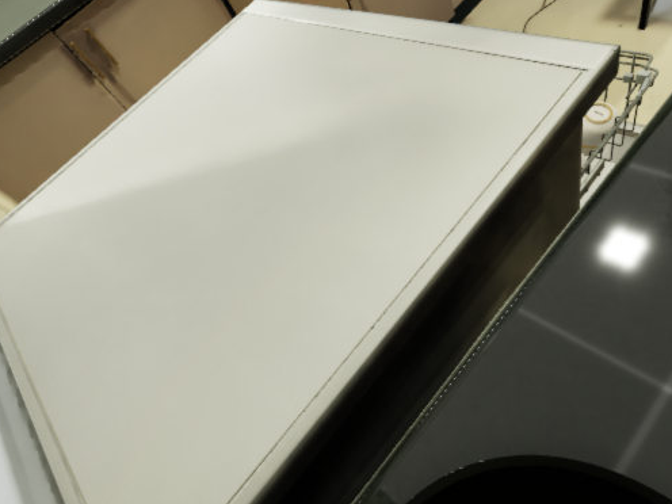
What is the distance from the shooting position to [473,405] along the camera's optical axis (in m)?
0.26

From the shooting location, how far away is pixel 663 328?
0.798 ft

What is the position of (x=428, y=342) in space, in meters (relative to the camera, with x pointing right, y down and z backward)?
(0.079, 0.076, -0.376)

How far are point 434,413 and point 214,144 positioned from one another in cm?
42.2

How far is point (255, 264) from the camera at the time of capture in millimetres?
414

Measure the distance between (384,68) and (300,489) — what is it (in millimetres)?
430

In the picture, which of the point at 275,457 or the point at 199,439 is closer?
the point at 275,457

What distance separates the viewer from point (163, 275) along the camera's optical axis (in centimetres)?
45.6

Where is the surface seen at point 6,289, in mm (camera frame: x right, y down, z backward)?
(-387, 44, -553)

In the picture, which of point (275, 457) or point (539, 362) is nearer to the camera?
point (539, 362)

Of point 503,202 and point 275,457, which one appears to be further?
point 503,202

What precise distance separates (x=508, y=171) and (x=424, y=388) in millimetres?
207

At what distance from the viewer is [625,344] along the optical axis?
246 millimetres

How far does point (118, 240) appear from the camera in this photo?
520mm

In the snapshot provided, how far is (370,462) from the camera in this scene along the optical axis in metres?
0.40

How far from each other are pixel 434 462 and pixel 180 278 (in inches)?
11.61

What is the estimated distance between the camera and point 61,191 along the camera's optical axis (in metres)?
0.64
